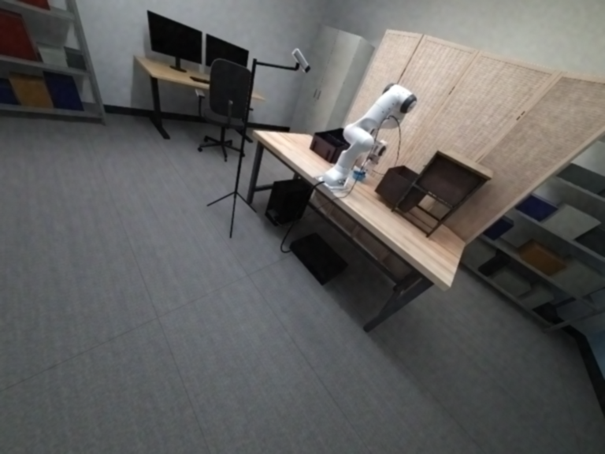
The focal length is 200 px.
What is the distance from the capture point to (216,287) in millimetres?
1398

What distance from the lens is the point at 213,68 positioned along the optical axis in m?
2.02

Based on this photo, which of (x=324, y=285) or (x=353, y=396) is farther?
(x=324, y=285)

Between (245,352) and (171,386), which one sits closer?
(171,386)

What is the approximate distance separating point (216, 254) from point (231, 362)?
0.78m

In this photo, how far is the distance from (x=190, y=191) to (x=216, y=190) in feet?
0.86

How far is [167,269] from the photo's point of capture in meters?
1.38

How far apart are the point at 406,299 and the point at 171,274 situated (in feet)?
5.15

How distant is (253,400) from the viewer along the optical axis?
1027 mm

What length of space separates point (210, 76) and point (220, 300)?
2.25 m

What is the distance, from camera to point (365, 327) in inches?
59.64

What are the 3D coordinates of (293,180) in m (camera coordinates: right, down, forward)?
(-0.095, -0.489, 2.043)

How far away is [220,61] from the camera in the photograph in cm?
199.6

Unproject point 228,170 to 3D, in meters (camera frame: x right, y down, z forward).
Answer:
(-0.984, -0.744, 2.586)

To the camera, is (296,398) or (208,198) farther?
(208,198)

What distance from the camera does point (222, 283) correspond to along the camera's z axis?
143.5cm

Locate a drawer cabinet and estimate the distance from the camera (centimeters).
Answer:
(464, 182), 113.1 centimeters

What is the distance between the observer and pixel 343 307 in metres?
1.63
